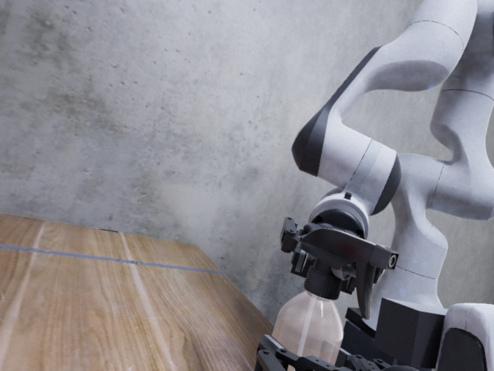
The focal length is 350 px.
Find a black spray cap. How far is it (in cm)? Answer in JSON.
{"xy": [340, 248], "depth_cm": 29.3}
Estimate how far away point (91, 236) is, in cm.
82.3
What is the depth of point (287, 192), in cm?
118.0
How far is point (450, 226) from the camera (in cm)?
167.4
